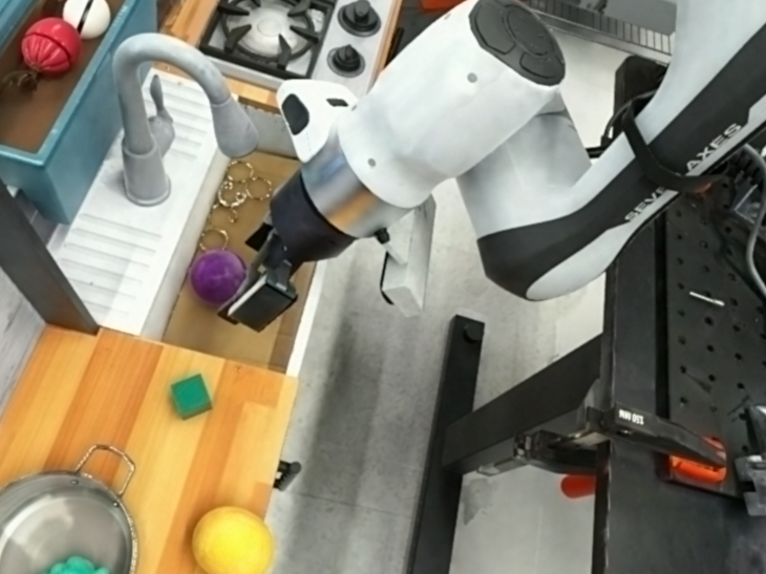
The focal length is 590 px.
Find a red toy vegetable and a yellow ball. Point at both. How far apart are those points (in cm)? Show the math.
Red toy vegetable: at (44, 44), depth ≈ 49.4 cm
Yellow ball: at (249, 539), depth ≈ 46.4 cm
Difference across the image ≈ 44.3 cm
Depth difference = 49.4 - 46.4 = 3.0 cm
Total distance = √(difference across the image² + depth difference²) = √(44.3² + 3.0²) = 44.4 cm
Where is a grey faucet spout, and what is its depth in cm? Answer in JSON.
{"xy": [233, 144], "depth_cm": 51.4}
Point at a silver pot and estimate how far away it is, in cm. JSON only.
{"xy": [5, 539], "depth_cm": 48.3}
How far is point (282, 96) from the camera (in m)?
0.44
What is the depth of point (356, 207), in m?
0.41
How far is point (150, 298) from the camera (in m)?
0.59
